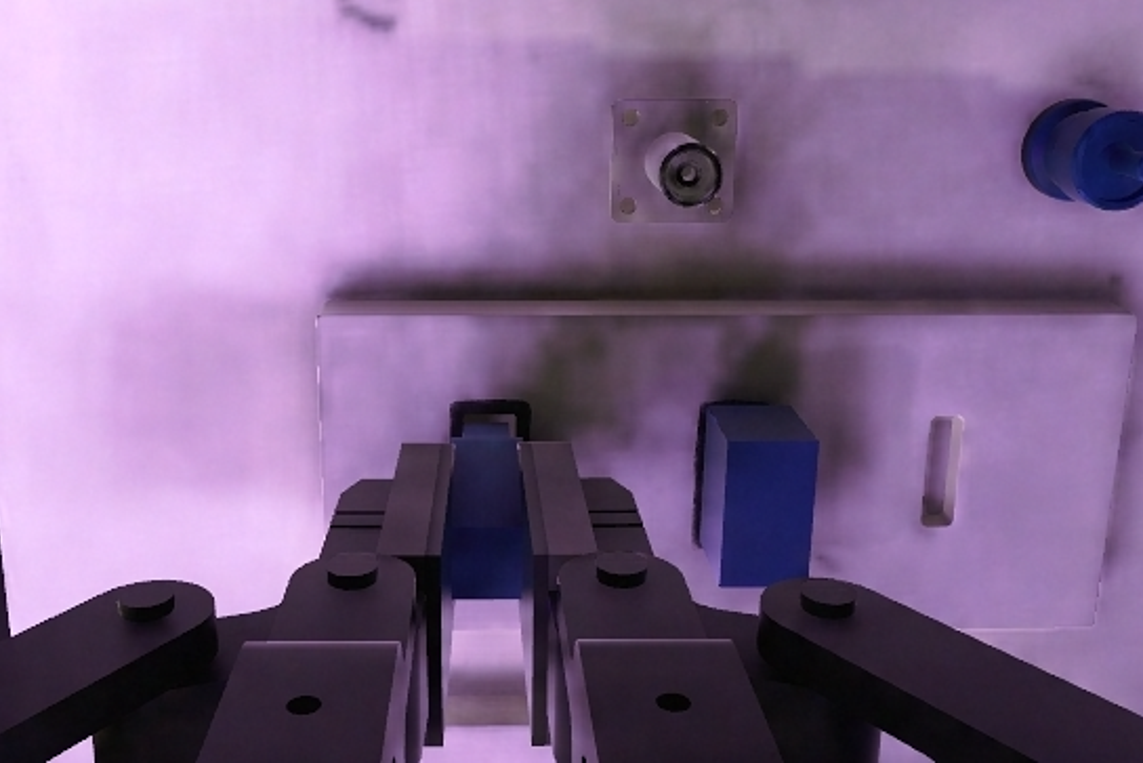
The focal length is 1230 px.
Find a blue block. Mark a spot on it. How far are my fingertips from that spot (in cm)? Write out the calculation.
Where the fingertips would meet: at (486, 534), depth ≈ 15.5 cm
Blue block: at (738, 524), depth ≈ 16.3 cm
Forward = object depth − fingertip depth = 16.3 − 15.5 = 0.8 cm
Right of the fingertips ≈ 3.4 cm
Down from the fingertips ≈ 0.0 cm
Total distance = √(forward² + right² + down²) = √(0.8² + 3.4² + 0.0²) = 3.5 cm
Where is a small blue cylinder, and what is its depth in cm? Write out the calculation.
Location: (1074, 165)
Edges: (1083, 203), (1105, 103)
Size in pixels = √((1105 − 1083)² + (203 − 103)²) = 102 px
Actual size ≈ 1.4 cm
Distance from the camera = focal length × actual size ÷ size in pixels = 1230 × 1.4 ÷ 102 = 16.9 cm
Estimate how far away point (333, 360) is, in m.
0.173
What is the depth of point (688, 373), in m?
0.174
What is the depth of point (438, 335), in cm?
17.2
